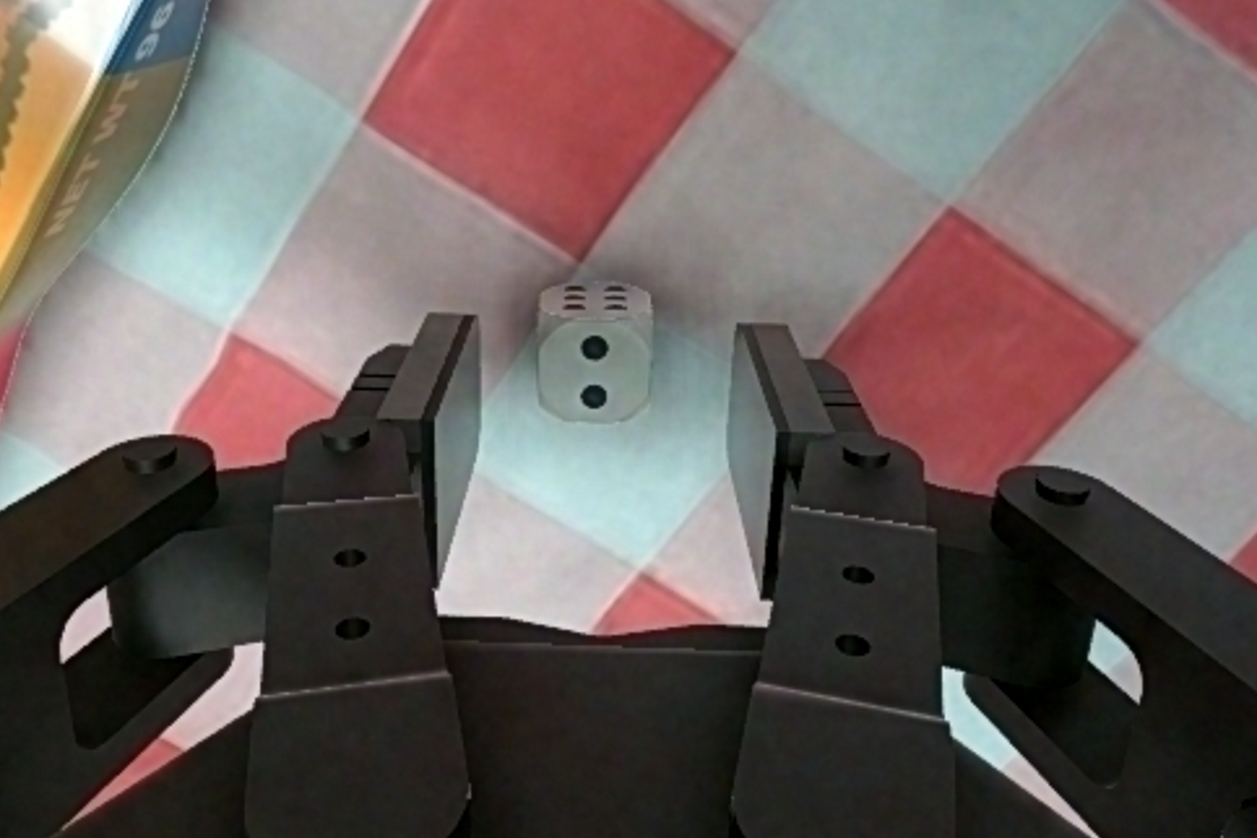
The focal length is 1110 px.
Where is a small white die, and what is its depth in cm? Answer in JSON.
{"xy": [597, 321], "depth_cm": 16.0}
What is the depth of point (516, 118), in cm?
16.7
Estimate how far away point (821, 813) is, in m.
0.060
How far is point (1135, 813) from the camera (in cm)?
9.5
